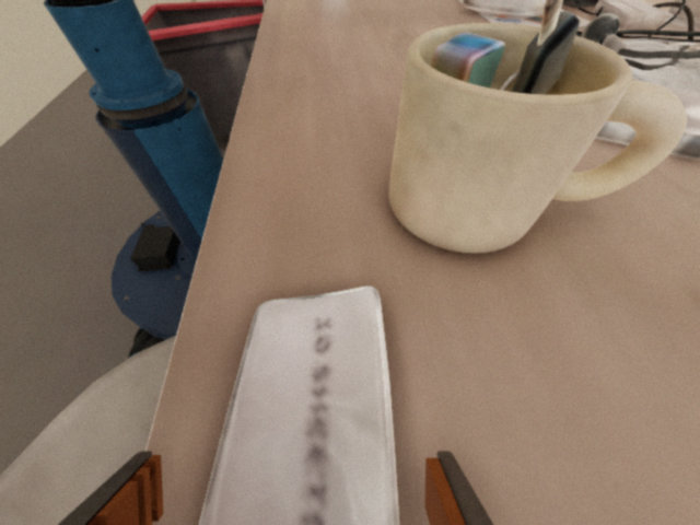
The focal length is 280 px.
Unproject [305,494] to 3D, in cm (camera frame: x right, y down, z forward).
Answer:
(-1.3, 6.9, 8.3)

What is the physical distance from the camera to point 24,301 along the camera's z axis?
39.12 inches

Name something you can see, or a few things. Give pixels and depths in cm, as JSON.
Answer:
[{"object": "cream mug", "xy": [465, 193], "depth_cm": 13.0}]

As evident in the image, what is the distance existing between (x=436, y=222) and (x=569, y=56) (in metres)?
0.103

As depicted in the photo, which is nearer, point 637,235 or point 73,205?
point 637,235

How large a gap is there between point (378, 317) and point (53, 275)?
4.868 ft

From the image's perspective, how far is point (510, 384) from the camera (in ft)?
0.400

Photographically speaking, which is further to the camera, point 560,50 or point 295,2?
point 295,2

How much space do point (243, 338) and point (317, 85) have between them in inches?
11.24

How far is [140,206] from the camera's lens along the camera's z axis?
1287 mm

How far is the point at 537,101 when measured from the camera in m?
0.096

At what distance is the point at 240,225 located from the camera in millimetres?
179

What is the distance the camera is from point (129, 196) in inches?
52.28

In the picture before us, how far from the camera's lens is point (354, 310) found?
0.395 feet

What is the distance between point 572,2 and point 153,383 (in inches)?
31.33

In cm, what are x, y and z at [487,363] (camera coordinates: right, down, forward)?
(6.3, 4.6, 12.7)

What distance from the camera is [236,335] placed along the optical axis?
136 mm

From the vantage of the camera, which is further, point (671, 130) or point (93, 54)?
point (93, 54)
